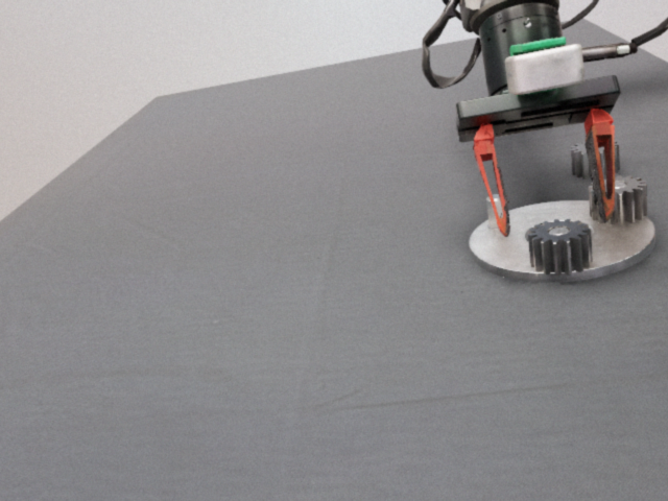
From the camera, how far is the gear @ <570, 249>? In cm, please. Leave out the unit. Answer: 52.5
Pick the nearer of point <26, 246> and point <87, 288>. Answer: point <87, 288>
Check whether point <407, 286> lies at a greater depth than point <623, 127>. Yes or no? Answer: No.
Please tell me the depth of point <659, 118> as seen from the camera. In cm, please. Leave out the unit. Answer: 84.0
